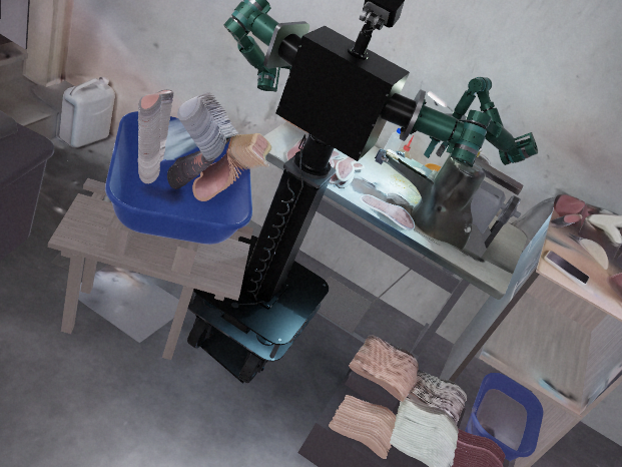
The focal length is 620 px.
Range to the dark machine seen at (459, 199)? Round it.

Approximately 239 cm.

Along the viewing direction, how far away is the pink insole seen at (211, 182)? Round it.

Close to 246 cm.

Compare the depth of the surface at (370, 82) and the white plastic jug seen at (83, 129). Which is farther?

The white plastic jug seen at (83, 129) sits farther back.

